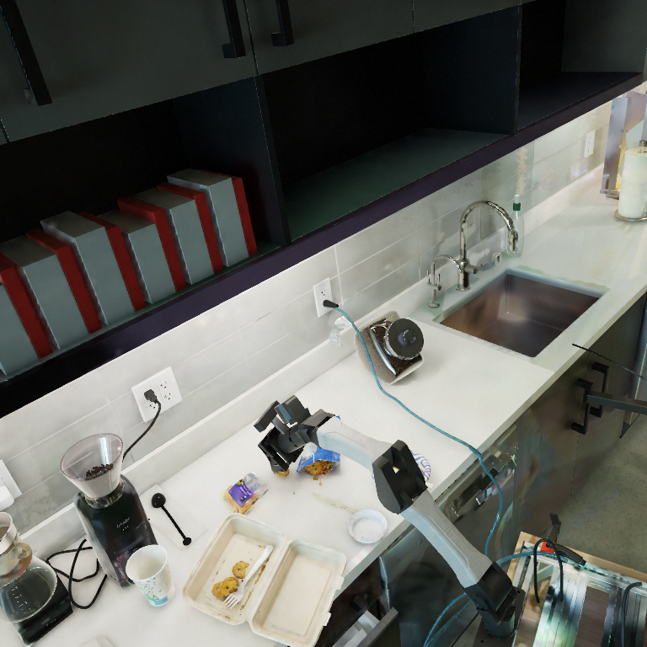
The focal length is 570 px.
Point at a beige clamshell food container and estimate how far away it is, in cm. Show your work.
Position in the image: (318, 574)
Opposite edges: (199, 555), (331, 605)
Size in the image = √((331 − 199)² + (605 − 555)²) = 141 px
True size ≈ 31.7 cm
Distance from the camera = focal length × true size / size in the image = 570 × 31.7 / 141 = 128.1 cm
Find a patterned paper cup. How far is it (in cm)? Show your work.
Position in the image: (152, 565)
Opposite edges: (143, 546), (156, 606)
Size in the image = √((156 − 143)² + (606 − 546)²) = 61 px
True size ≈ 13.3 cm
Distance from the camera = focal length × true size / size in the image = 570 × 13.3 / 61 = 124.3 cm
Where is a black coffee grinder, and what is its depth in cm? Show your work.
Position in the image: (96, 521)
Opposite edges: (91, 544), (149, 518)
Size in the image = √((149 − 91)² + (544 − 518)²) = 64 px
True size ≈ 14.6 cm
Distance from the camera = focal length × true size / size in the image = 570 × 14.6 / 64 = 130.0 cm
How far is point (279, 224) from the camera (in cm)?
120.0
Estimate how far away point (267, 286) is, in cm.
166.5
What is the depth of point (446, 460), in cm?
152.5
